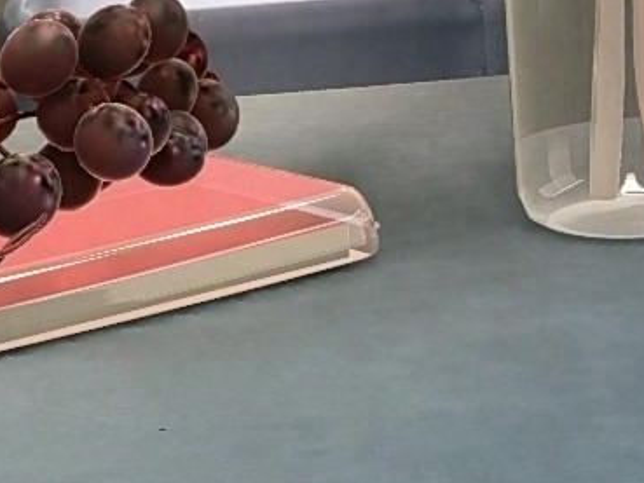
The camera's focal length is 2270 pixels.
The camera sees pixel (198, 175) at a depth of 55.2 cm.
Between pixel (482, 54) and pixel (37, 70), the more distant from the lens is pixel (482, 54).
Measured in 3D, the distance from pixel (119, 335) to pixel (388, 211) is 11.6 cm.
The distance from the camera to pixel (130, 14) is 52.4 cm.
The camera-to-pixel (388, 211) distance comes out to 59.2 cm.
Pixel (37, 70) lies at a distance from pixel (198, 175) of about 5.7 cm.
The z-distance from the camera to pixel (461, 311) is 49.5 cm.
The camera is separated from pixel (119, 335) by 49.7 cm.
